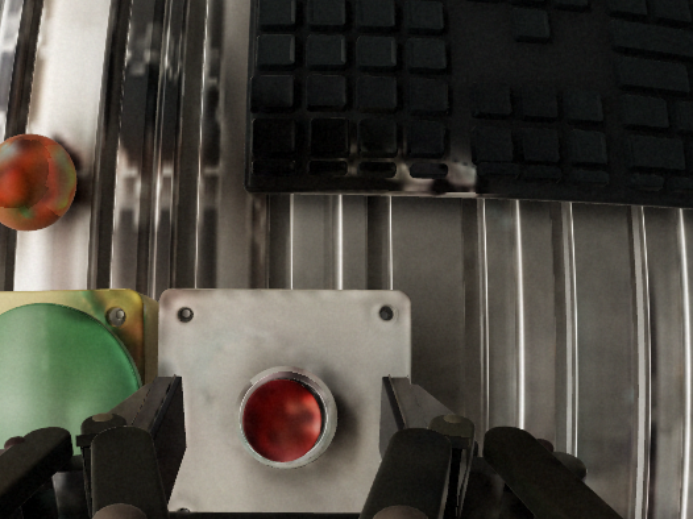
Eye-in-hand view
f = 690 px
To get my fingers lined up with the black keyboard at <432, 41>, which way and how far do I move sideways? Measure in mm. 59 mm to the right.
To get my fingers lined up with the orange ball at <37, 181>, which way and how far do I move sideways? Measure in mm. 95 mm to the left.
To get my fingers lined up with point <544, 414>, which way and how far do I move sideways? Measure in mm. 107 mm to the right.
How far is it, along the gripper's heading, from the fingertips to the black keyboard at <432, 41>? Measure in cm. 12.2 cm.
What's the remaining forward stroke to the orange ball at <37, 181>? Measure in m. 0.088 m.
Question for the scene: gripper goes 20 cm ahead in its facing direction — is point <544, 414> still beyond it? No.
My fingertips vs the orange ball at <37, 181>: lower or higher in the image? Lower.
